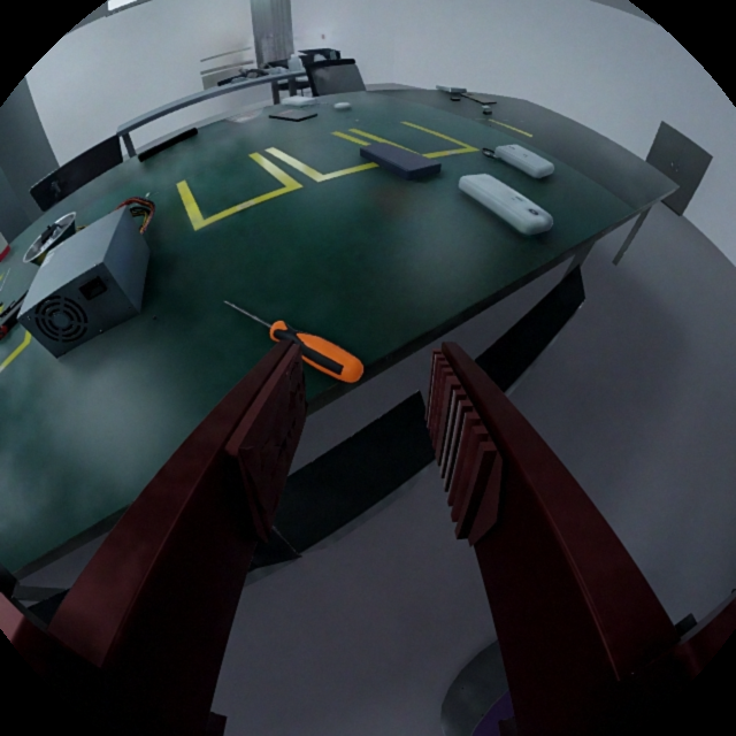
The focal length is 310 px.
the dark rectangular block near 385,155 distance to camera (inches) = 18.1
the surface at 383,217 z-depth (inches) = 14.9
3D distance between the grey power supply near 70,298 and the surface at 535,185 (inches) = 29.9
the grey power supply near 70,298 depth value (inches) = 8.7
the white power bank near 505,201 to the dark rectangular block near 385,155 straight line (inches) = 9.2
